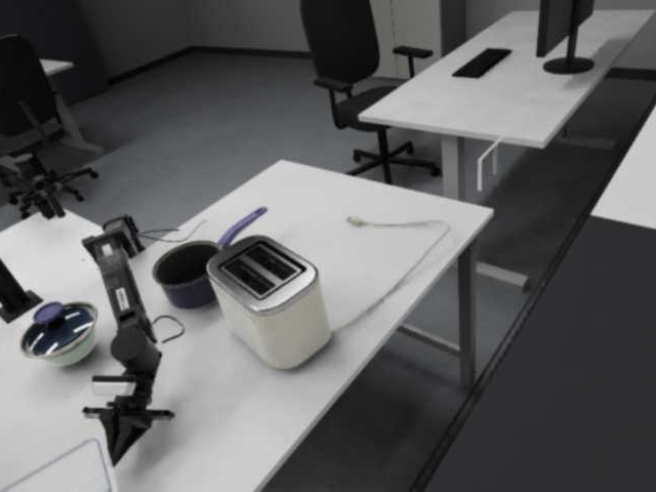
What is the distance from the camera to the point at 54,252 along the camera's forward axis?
1550mm

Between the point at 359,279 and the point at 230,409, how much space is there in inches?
16.53

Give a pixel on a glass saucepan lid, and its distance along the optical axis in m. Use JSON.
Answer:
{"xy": [45, 342], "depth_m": 1.034}

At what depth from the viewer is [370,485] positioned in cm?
150.6

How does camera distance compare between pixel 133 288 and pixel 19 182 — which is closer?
pixel 133 288

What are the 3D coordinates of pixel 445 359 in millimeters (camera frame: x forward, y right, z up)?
(1838, 453, -437)

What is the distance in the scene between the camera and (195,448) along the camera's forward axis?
2.839ft

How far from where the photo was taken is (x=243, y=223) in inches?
49.92

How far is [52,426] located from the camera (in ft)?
3.160

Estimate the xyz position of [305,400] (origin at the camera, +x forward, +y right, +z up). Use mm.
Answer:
(904, -41, -290)

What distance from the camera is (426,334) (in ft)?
5.637

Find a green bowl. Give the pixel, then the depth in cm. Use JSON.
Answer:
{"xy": [67, 358], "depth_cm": 105.5}

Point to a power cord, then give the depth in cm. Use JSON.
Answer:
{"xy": [353, 219], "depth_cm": 133.1}

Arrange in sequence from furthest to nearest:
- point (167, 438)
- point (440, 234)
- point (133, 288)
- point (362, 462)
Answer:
point (362, 462)
point (440, 234)
point (133, 288)
point (167, 438)

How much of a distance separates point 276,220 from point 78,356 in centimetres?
62.0

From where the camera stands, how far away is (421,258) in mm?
1140

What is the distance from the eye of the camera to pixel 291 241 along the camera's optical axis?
1.330m

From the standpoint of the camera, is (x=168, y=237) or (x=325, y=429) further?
(x=325, y=429)

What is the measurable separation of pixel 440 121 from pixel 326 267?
89.4 centimetres

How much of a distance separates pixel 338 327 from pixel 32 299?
0.899 m
